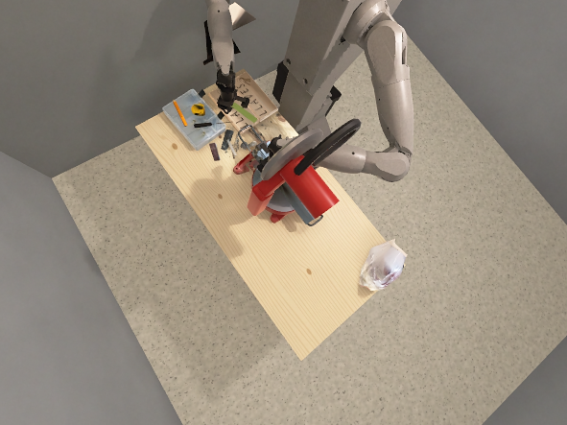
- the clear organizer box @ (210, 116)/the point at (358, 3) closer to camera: The point at (358, 3)
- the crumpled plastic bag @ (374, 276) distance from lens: 127.4cm
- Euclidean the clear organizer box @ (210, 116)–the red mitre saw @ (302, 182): 75.0cm
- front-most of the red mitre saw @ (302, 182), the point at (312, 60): The red mitre saw @ (302, 182)
